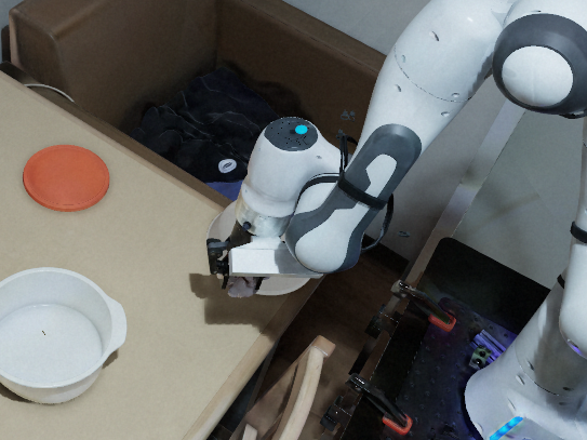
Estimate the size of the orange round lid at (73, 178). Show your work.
Real size: about 15.6 cm
Edge pixels: (22, 178), (109, 178)
Size in the image = 109 - 22 = 87 px
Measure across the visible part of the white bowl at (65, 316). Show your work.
Real size: about 20.2 cm
Edge pixels: (0, 382), (86, 277)
Size in the image = sqrt((86 - 0)^2 + (382 - 277)^2) = 136 px
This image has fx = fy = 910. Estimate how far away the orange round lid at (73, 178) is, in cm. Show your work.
Distance = focal length * real size / size in the image = 910 * 15.6 / 87 = 163.2 cm
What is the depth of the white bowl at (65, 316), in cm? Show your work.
Distance = focal length * real size / size in the image = 910 * 20.2 / 136 = 135.2 cm
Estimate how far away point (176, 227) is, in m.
1.634
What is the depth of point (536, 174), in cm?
231.2
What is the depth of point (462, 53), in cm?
98.2
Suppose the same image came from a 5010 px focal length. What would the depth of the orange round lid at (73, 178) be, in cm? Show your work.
Distance = focal length * real size / size in the image = 5010 * 15.6 / 87 = 898.3 cm
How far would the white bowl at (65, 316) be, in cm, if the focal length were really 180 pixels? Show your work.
Distance = focal length * real size / size in the image = 180 * 20.2 / 136 = 26.7 cm
